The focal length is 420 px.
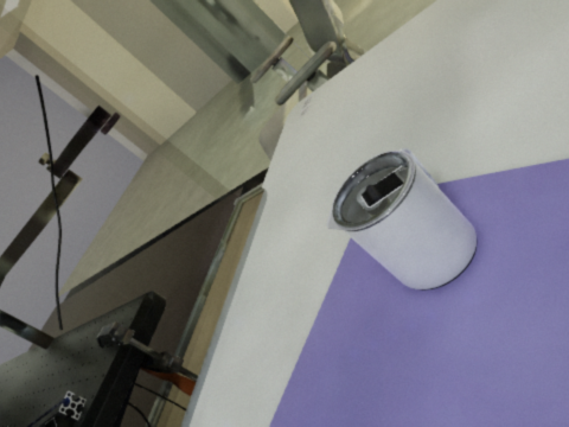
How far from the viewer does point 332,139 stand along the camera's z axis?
746mm

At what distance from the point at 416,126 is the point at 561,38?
0.175 metres

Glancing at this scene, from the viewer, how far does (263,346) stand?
524 mm

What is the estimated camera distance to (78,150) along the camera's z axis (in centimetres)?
67.3

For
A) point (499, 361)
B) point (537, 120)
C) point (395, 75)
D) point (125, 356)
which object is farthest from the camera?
point (395, 75)

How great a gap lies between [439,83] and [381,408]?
444 millimetres

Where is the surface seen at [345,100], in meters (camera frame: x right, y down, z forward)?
(0.114, -0.214, 0.809)

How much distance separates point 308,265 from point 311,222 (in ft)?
0.275

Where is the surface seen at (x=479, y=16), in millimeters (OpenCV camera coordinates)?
(284, -289, 639)

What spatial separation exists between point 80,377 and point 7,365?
2.347 feet

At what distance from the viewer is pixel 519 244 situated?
1.174 ft

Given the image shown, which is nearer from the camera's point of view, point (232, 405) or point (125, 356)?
point (232, 405)

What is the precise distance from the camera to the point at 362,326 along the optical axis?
425mm

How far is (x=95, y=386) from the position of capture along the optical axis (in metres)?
0.578

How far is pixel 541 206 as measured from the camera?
366mm

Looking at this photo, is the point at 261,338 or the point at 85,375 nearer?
the point at 261,338

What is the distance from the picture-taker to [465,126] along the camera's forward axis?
0.506 metres
